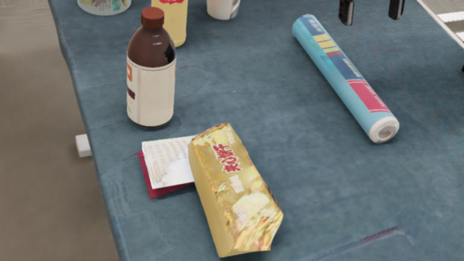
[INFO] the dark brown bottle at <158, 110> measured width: 2.7in.
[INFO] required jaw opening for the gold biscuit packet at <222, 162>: 3.4in.
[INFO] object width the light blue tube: 1.9in.
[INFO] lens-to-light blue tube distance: 41.6in.
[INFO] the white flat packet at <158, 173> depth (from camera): 35.0in.
